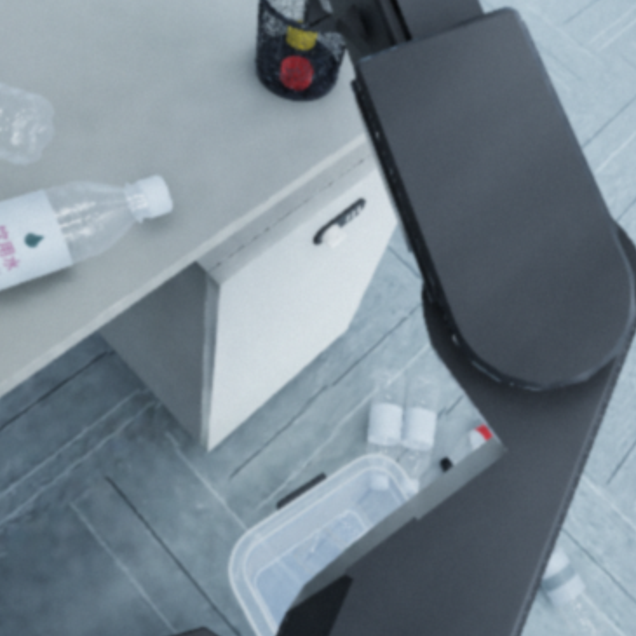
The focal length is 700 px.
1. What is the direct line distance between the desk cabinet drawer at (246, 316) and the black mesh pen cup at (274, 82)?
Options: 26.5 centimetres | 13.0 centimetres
26.5 centimetres
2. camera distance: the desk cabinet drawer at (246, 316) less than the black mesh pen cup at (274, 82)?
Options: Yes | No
No
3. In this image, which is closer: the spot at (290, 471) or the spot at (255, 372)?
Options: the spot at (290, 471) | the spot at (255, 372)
the spot at (255, 372)
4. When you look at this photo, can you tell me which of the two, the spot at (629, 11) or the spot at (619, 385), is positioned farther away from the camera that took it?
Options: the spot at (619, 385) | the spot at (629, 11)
the spot at (629, 11)
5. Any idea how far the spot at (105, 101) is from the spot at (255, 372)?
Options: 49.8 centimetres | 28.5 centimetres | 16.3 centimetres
49.8 centimetres
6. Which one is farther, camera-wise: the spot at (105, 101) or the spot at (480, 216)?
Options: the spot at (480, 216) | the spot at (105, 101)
the spot at (105, 101)
